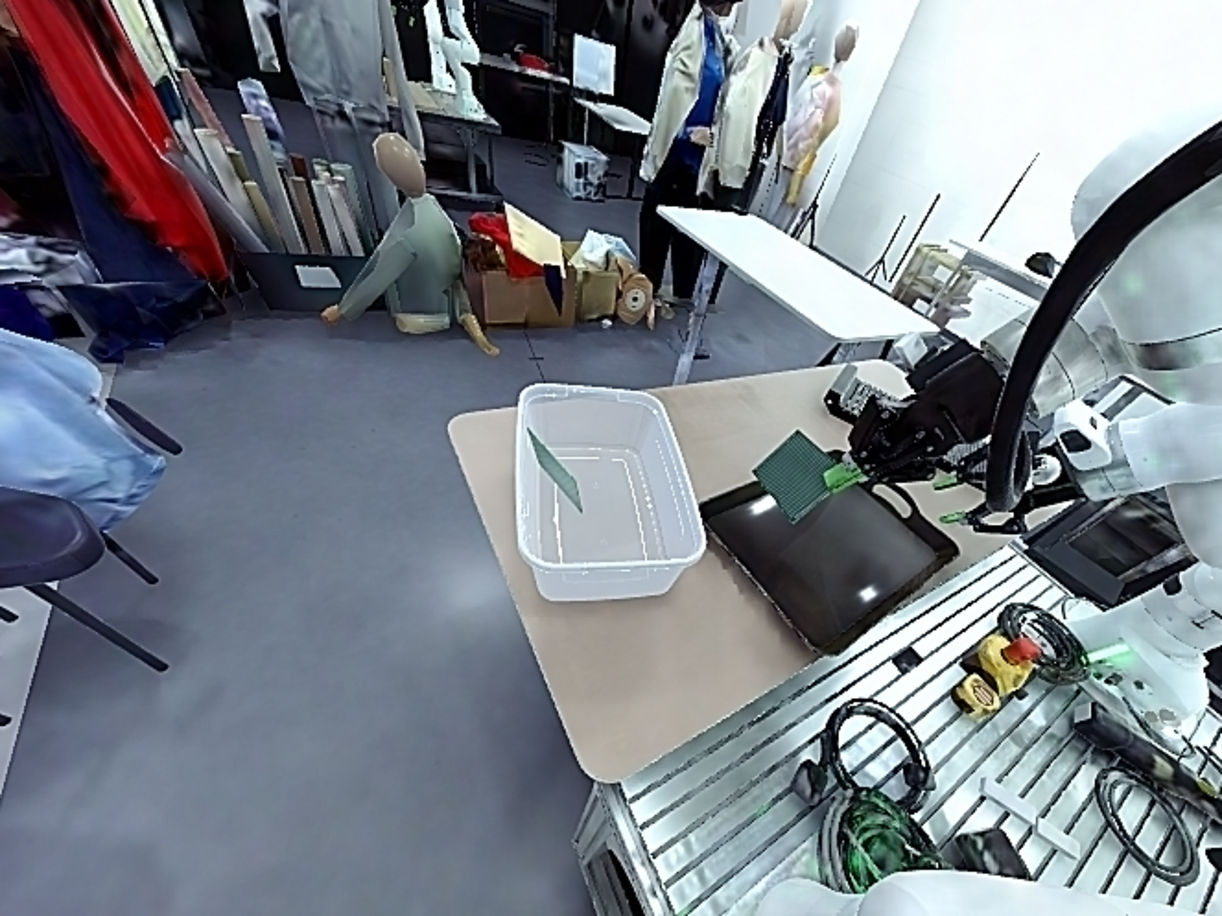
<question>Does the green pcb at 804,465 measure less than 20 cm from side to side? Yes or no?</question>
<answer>yes</answer>
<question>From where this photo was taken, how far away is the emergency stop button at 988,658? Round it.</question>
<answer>72 cm</answer>
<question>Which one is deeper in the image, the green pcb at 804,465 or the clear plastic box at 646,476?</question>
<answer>the clear plastic box</answer>
